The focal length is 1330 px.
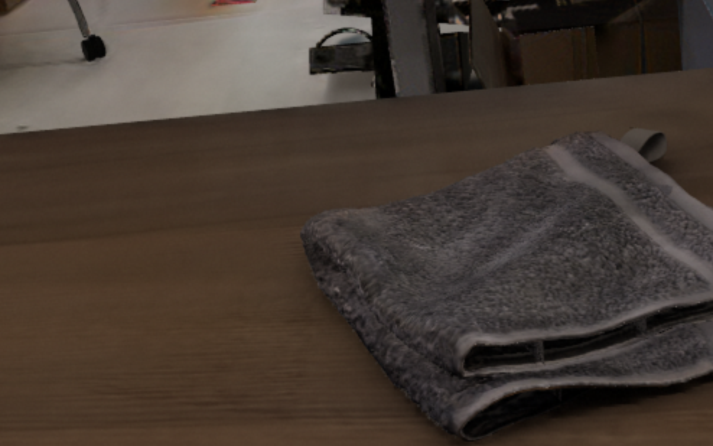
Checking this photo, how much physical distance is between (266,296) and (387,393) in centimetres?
11.0

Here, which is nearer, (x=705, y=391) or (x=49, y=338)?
(x=705, y=391)

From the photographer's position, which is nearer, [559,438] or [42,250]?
[559,438]

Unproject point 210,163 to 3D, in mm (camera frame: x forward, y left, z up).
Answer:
(799, 88, 36)

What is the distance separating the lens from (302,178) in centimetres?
76.0

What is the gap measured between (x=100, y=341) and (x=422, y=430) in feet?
0.592

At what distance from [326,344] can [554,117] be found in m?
0.250

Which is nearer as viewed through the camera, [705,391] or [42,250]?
[705,391]

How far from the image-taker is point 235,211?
2.412 feet

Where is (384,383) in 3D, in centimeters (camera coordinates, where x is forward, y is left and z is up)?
(56.5, -1.2, -6.8)

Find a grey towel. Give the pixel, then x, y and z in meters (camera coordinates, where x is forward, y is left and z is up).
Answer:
(589,280), at (0.567, -0.098, -0.024)

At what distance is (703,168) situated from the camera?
695mm

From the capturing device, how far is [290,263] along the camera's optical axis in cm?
67.2

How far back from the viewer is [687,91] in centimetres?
78.4

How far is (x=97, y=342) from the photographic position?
0.631 metres

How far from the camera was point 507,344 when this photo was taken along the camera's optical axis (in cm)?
51.9

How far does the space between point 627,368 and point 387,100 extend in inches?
13.79

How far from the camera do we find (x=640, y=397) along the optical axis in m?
0.530
